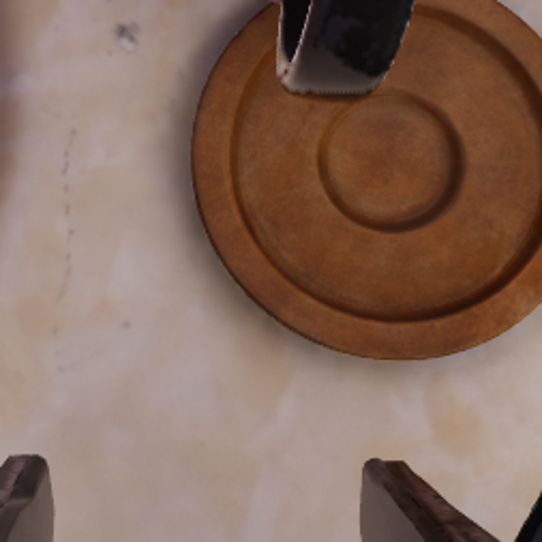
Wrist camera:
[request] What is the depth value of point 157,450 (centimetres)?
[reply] 24.5 centimetres from the camera.
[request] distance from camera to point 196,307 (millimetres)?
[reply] 251 millimetres, roughly.
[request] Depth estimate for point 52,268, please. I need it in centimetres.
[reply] About 24.7 centimetres from the camera.
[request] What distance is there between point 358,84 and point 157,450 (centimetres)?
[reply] Looks like 14.2 centimetres.
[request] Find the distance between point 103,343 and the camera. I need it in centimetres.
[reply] Depth: 24.6 centimetres.
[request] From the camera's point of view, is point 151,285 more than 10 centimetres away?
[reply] Yep
